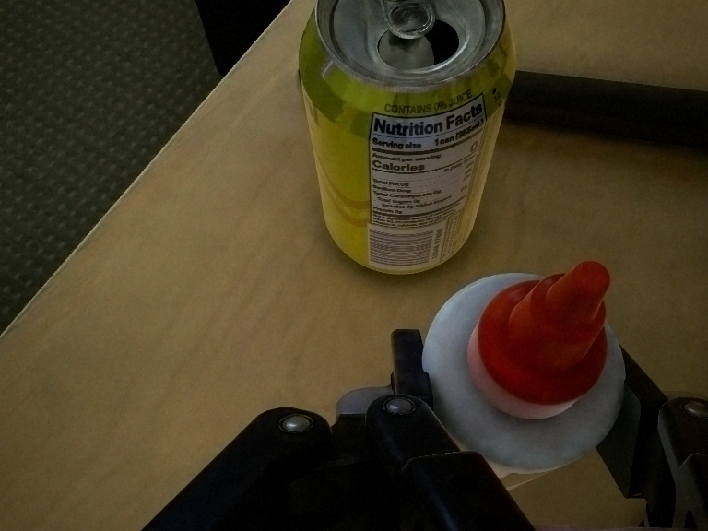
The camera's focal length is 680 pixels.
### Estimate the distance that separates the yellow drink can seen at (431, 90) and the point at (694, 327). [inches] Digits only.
6.7

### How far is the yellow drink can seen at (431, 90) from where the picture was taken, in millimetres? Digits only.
184

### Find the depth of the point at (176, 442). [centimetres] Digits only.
26.9

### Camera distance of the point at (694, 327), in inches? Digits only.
11.1

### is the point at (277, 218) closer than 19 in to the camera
Yes

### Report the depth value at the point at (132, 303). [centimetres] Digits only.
29.3

